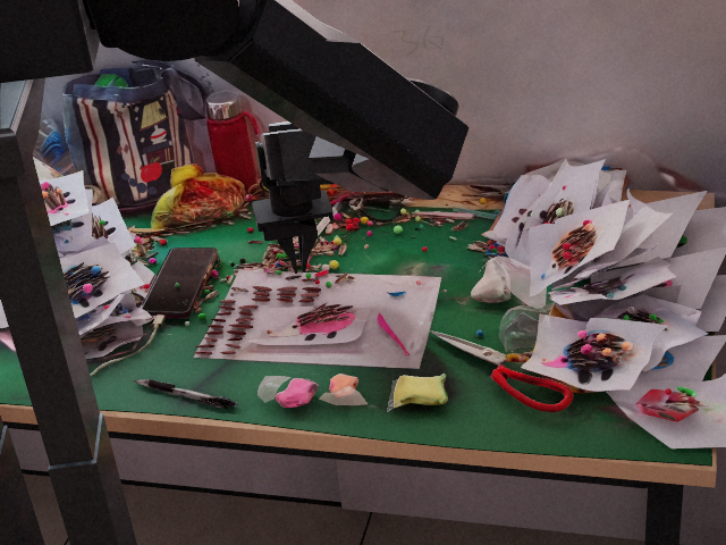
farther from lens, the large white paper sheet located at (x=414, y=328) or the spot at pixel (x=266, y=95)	The large white paper sheet located at (x=414, y=328)
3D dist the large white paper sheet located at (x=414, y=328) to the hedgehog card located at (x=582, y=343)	0.24 m
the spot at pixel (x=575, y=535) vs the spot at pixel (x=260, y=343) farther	The spot at pixel (x=575, y=535)
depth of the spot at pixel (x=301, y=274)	1.75 m
